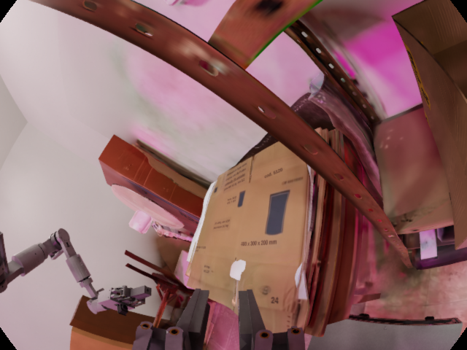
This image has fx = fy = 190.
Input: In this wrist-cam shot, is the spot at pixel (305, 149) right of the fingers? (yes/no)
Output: Yes.
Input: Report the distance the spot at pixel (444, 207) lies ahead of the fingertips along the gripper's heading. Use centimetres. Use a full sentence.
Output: The along-axis distance from the fingertips to the spot at pixel (444, 207) works out to 5.0 cm.
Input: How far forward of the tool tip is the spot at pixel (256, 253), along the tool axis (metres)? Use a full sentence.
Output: Along the tool axis, the spot at pixel (256, 253) sits beyond the tool tip by 0.277 m.
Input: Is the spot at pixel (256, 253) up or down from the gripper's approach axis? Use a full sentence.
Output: In the end effector's frame, the vertical direction toward the spot at pixel (256, 253) is down.
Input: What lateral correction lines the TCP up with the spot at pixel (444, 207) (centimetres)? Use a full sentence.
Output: Seen from the wrist camera, the spot at pixel (444, 207) is offset from the fingertips by 40.0 cm to the right.
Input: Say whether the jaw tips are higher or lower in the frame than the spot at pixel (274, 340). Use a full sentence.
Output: In the frame, the jaw tips appear higher than the spot at pixel (274, 340).
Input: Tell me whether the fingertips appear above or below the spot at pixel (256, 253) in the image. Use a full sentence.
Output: The fingertips appear below the spot at pixel (256, 253) in the image.
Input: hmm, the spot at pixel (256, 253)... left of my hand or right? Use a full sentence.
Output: The spot at pixel (256, 253) lies to the gripper's right.
